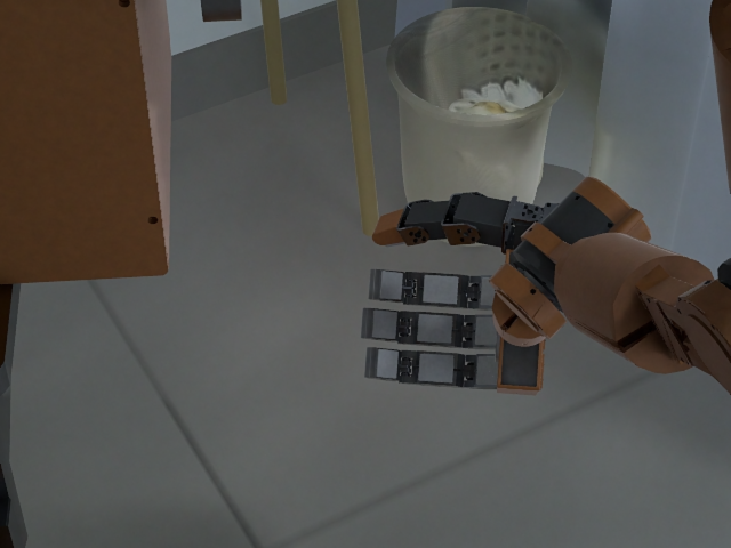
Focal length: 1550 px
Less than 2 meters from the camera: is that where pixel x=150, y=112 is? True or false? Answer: true
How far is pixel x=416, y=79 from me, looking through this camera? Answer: ~2.19 meters
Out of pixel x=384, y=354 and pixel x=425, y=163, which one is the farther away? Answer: pixel x=425, y=163
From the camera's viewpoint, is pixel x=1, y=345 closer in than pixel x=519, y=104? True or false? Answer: true
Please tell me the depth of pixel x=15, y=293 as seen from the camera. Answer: ~0.69 meters
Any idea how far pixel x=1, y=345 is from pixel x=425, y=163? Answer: ~1.50 meters
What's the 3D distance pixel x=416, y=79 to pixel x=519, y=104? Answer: ~0.16 meters
